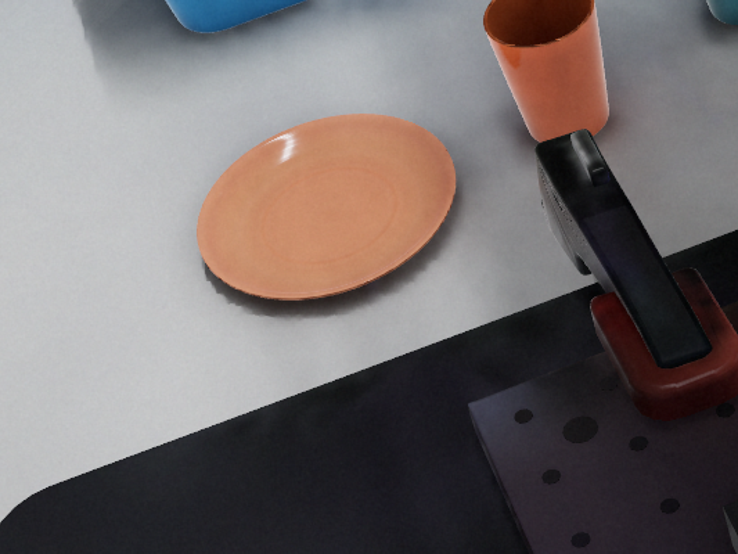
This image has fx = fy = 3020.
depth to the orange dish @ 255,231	112.1 cm
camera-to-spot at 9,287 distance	114.1 cm
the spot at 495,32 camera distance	110.5 cm
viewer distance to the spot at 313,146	114.7 cm
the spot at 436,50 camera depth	117.9 cm
